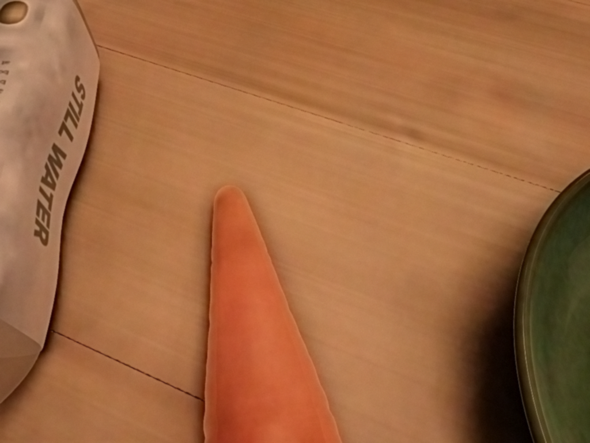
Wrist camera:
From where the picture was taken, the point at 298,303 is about 0.193 metres away.
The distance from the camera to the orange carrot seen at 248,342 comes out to 0.151 metres.
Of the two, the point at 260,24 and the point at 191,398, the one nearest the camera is the point at 191,398.
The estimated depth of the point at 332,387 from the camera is 0.177 metres.
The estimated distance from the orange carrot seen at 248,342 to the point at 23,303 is 0.077 metres.
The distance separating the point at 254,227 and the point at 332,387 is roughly 0.068 metres.
